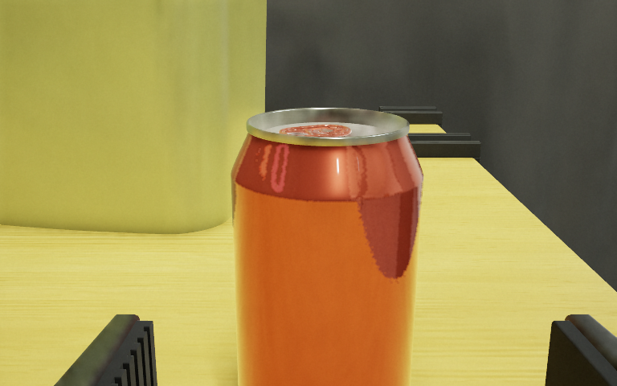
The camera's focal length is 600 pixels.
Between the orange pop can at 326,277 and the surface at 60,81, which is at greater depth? Looks like the surface at 60,81.
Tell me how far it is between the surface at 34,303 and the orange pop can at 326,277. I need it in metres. Looks like 0.207 m.
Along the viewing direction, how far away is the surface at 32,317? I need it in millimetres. Close to 303 mm.
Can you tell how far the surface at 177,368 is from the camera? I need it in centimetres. Close to 26.1 cm.
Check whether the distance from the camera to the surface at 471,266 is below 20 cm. no
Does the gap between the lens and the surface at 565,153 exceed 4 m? no
